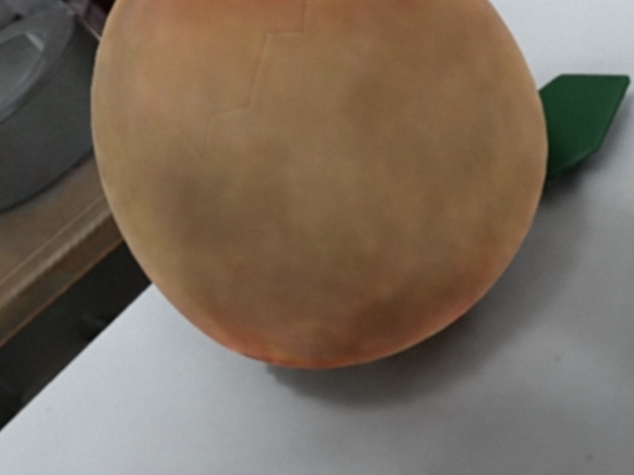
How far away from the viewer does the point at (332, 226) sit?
11.6cm
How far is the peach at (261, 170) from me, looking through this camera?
11.4cm
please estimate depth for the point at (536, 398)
13.4cm
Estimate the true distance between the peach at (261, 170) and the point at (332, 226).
1.2cm
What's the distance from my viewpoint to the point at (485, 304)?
15.4cm
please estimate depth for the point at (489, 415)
13.7cm
